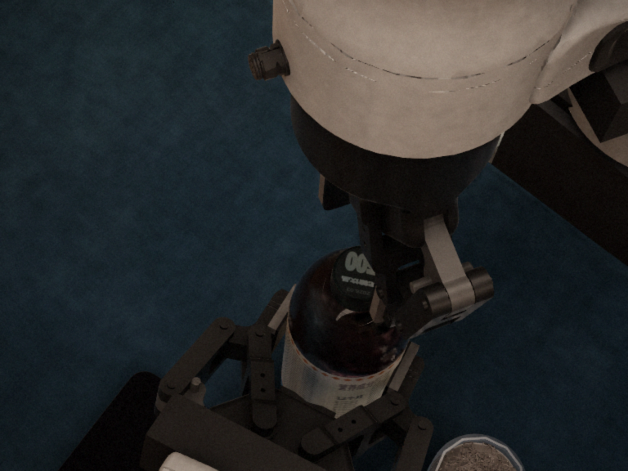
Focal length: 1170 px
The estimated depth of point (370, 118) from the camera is 33.7 cm.
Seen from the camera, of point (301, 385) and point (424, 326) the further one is point (301, 385).
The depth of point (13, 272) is 75.4 cm.
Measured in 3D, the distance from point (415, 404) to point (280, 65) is 42.2 cm.
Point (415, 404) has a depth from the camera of 73.4 cm.
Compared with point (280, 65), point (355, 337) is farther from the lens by 21.0 cm.
